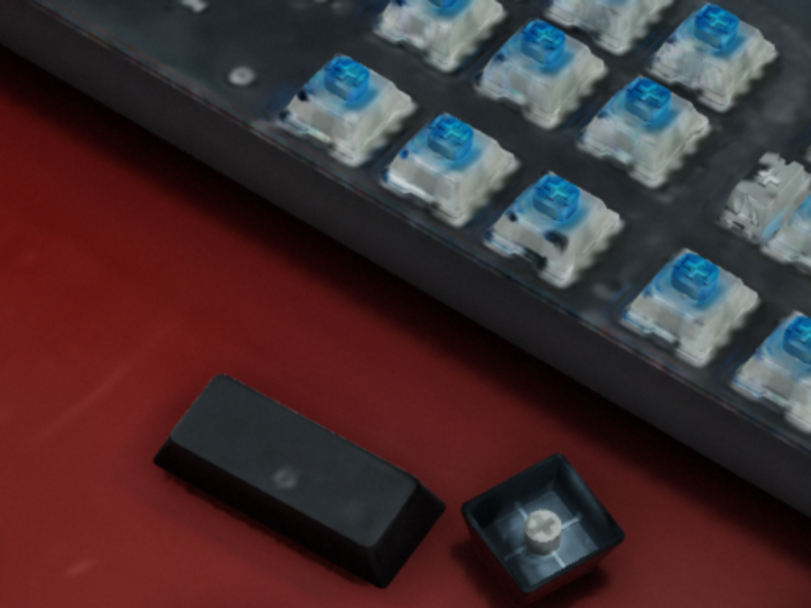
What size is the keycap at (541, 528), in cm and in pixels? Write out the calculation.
Physical size ≈ 1.9 cm
Opposite edges: (483, 560), (597, 498)
Size in the image = √((597 − 483)² + (560 − 498)²) = 130 px
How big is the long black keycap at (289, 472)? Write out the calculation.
Physical size ≈ 4.0 cm
Opposite edges: (184, 414), (419, 544)
Size in the image = √((419 − 184)² + (544 − 414)²) = 269 px
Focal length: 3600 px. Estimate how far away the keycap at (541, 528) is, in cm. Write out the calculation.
Distance = focal length × physical size ÷ size in the image = 3600 × 1.9 ÷ 130 = 52.6 cm
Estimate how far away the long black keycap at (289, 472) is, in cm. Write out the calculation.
Distance = focal length × physical size ÷ size in the image = 3600 × 4.0 ÷ 269 = 53.5 cm
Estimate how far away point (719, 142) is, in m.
0.552
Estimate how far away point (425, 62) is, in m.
0.559
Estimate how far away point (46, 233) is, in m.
0.567
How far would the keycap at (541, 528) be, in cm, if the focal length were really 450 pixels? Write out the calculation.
Distance = focal length × physical size ÷ size in the image = 450 × 1.9 ÷ 130 = 6.6 cm
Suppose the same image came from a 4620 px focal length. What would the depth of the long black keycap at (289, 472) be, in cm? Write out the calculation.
Distance = focal length × physical size ÷ size in the image = 4620 × 4.0 ÷ 269 = 68.7 cm
